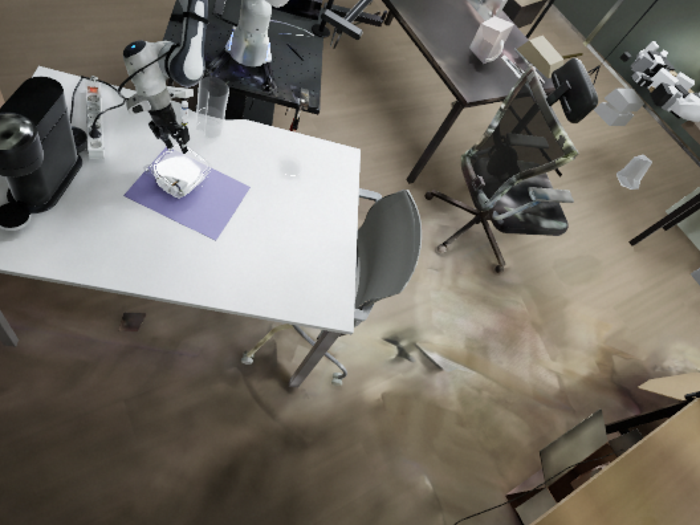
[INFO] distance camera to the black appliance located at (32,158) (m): 1.27
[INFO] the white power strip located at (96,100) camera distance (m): 1.70
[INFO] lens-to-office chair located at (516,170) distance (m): 2.31
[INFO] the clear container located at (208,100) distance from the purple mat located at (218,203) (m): 0.35
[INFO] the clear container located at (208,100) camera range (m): 1.65
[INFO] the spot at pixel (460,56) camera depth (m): 2.64
